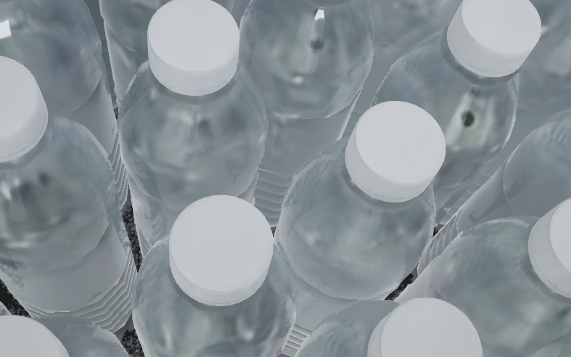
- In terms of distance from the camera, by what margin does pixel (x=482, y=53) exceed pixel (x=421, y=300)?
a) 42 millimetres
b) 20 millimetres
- a
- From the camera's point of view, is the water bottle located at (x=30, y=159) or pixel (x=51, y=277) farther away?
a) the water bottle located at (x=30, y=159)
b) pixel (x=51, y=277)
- b
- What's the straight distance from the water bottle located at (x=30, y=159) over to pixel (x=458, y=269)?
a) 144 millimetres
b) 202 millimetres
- a
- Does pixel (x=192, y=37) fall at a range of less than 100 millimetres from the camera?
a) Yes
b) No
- b
